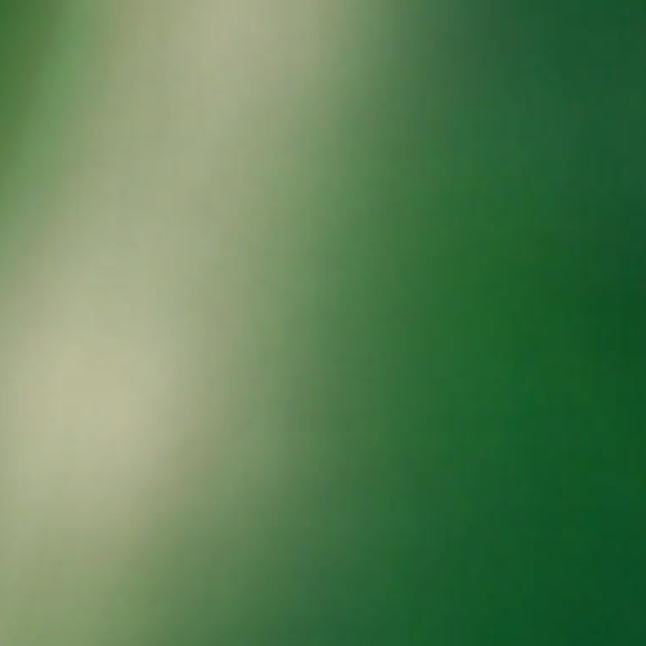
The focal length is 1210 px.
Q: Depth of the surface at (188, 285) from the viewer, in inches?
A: 5.5 inches
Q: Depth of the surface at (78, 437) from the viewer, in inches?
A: 5.2 inches
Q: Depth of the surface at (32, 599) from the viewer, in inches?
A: 4.9 inches
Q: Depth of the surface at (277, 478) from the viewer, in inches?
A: 5.1 inches
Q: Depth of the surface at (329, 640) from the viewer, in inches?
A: 4.8 inches
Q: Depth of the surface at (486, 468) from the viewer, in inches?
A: 5.1 inches
